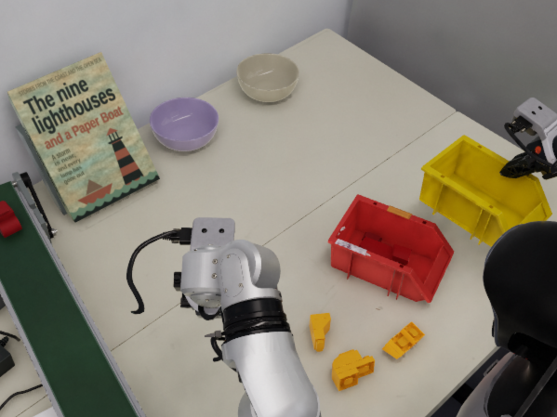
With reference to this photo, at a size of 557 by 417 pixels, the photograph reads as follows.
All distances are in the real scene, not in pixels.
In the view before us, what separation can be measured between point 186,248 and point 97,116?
0.913 feet

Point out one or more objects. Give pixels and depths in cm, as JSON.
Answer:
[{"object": "yellow bin", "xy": [470, 167], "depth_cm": 121.5}, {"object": "book", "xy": [103, 158], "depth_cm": 129.9}, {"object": "beige bowl", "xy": [277, 80], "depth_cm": 158.3}, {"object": "green conveyor belt", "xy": [72, 339], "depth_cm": 105.3}, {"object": "red bin", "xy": [413, 236], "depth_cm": 124.0}, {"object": "purple bowl", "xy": [180, 126], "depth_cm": 146.9}]

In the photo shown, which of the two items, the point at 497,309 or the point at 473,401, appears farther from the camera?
the point at 473,401

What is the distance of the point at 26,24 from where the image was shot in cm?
118.8

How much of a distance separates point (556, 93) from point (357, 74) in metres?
0.45

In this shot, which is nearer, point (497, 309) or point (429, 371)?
point (497, 309)

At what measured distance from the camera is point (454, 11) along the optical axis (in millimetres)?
1635

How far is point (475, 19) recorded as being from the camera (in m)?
1.62

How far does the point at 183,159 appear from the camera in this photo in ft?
4.63

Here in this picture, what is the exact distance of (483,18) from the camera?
1.61 metres

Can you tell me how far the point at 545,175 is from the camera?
1.10 meters

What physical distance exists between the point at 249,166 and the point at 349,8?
24.27 inches

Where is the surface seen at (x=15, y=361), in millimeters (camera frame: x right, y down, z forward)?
(-389, 227, 1098)

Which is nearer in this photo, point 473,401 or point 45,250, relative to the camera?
point 473,401

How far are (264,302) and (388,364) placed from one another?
474 mm

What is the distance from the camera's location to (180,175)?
1382 mm

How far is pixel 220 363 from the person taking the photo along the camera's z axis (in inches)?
43.52

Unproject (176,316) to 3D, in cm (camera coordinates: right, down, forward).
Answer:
(-16.1, 16.9, 116.2)
